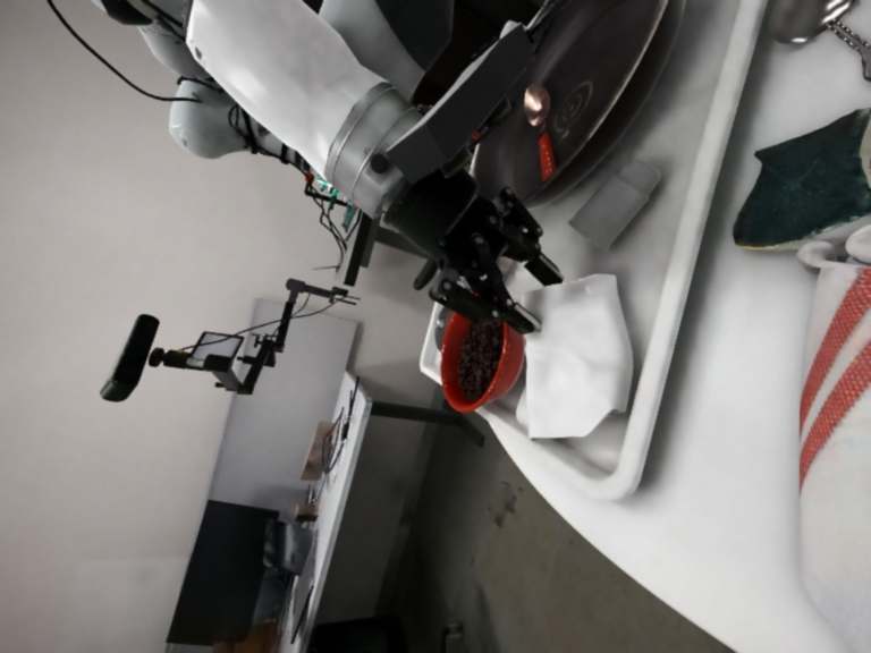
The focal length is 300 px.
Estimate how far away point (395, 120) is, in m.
0.21
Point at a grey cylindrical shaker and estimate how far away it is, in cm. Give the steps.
Location: (601, 229)
Edges: (600, 187), (634, 215)
Size in the image = sqrt((634 - 600)^2 + (215 - 187)^2) = 44 px
Physical size ≈ 3.9 cm
Distance = focal length * physical size / size in the image = 300 * 3.9 / 44 = 26.6 cm
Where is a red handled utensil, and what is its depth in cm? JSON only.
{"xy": [540, 108], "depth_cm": 45.3}
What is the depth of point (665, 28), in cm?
24.6
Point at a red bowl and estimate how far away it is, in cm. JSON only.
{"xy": [453, 344], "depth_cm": 46.4}
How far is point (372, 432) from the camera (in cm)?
197.6
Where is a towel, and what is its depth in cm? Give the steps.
Location: (584, 344)
Edges: (574, 281), (574, 436)
Size in the image = 436 - 281 = 155 px
Physical size ≈ 13.0 cm
Distance = focal length * physical size / size in the image = 300 * 13.0 / 155 = 25.2 cm
